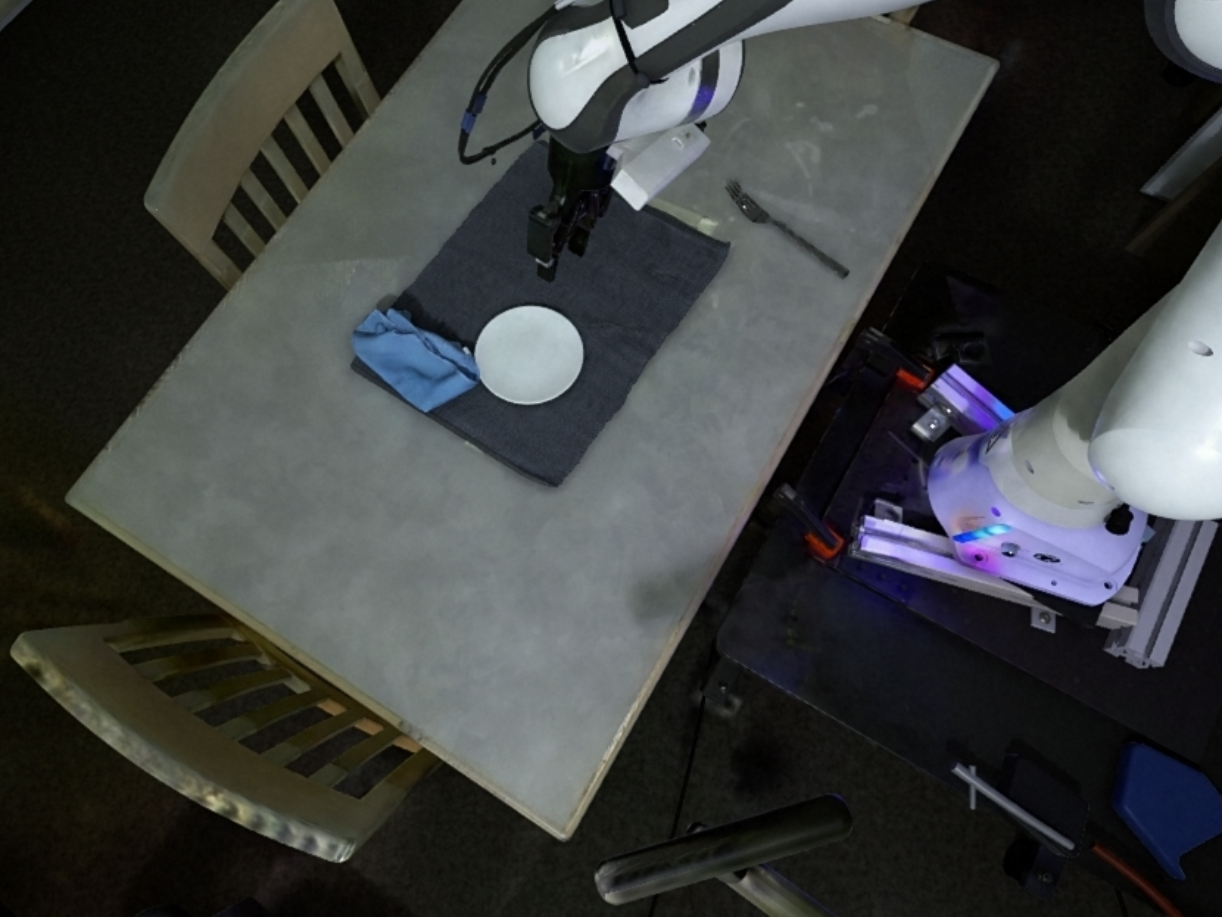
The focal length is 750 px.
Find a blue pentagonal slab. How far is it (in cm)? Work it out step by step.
Pixel: (1160, 807)
Edges: (1132, 830), (1201, 772)
Size in the image = √((1201 − 1132)² + (830 − 772)²) = 90 px
Real size ≈ 9.5 cm
Depth = focal length × real size / size in the image = 750 × 9.5 / 90 = 79.2 cm
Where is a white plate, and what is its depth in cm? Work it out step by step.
Pixel: (552, 361)
Edges: (474, 355), (583, 355)
Size in the image = 583 − 474 = 109 px
Real size ≈ 13.9 cm
Depth = focal length × real size / size in the image = 750 × 13.9 / 109 = 95.6 cm
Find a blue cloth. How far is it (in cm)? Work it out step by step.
Pixel: (421, 362)
Edges: (368, 315), (460, 394)
Size in the image = √((460 − 368)² + (394 − 315)²) = 121 px
Real size ≈ 15.9 cm
Depth = focal length × real size / size in the image = 750 × 15.9 / 121 = 98.6 cm
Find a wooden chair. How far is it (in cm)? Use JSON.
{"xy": [259, 97], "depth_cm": 103.8}
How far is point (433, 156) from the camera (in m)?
1.08
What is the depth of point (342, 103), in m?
2.07
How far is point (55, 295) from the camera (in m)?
1.95
